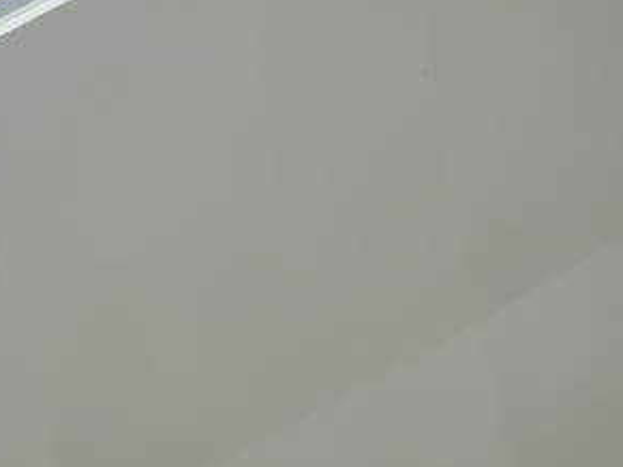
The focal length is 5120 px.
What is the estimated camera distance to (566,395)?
4.551m

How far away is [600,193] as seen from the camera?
14.540 feet

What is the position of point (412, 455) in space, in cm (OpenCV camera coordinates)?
(8.8, 19.4, 448.7)

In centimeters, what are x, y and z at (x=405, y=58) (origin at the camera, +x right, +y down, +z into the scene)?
(7.7, -14.3, 419.5)

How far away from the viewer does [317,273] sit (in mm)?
4292

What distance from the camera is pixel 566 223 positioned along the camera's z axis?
4.429 meters

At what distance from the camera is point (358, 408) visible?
174.04 inches

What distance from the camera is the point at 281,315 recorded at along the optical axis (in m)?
4.300

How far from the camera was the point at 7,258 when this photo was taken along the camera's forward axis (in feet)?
13.407

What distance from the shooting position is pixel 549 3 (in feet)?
13.951

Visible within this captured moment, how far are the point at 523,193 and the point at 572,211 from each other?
0.224 ft

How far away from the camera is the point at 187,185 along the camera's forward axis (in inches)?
163.24

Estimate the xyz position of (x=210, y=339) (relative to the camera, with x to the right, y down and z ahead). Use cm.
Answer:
(-8.4, 8.8, 427.1)
